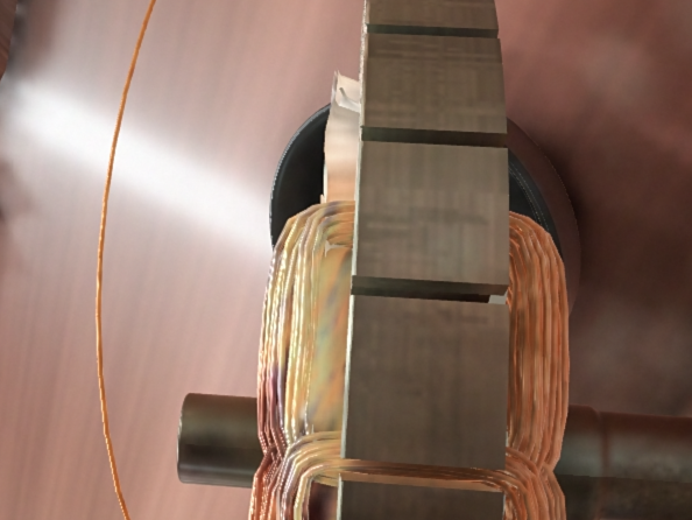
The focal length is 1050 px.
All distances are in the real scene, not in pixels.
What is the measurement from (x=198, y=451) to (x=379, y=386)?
62 mm

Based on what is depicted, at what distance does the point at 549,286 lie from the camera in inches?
3.88

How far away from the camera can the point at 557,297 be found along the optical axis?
0.098 m

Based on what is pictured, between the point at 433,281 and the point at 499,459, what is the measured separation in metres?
0.015

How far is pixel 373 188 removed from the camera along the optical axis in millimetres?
86

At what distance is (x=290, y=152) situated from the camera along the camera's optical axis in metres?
0.200

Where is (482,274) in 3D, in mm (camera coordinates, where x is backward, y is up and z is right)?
(-83, -1, 11)

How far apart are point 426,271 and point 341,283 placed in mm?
16

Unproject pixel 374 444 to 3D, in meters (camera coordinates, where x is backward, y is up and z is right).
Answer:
(-0.079, -0.014, 0.002)

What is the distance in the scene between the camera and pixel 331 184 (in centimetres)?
11.7

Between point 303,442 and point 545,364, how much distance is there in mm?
23

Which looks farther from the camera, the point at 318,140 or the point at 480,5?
the point at 318,140

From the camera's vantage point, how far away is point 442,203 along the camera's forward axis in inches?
3.37

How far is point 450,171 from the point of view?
8.7cm

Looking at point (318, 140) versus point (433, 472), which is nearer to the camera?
point (433, 472)

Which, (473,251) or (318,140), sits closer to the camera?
(473,251)

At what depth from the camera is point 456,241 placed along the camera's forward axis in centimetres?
8.4
